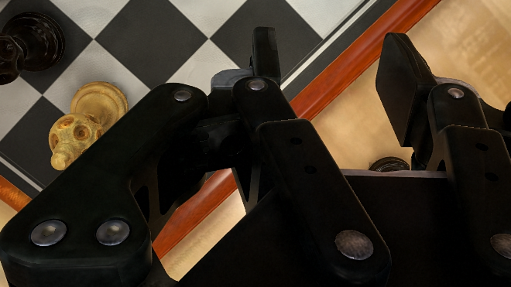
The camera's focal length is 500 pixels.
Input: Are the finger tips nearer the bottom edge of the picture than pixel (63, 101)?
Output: Nope.
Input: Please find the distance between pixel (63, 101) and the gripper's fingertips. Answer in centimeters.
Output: Measured at the fingertips, my distance to pixel (63, 101) is 14.7 centimeters.
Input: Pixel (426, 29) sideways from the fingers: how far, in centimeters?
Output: Relative to the jaws, the side-to-side position of pixel (426, 29) is 7.0 centimeters to the right.
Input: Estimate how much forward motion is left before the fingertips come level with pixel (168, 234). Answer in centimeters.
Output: Depth-wise, along the approach, pixel (168, 234) lies in front of the fingers by 4.5 centimeters.
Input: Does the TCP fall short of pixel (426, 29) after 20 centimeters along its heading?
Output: Nope.
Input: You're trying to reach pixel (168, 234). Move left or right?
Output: Pixel (168, 234) lies to the gripper's left.
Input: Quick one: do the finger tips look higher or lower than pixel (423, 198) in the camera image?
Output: The finger tips are higher in the camera image.
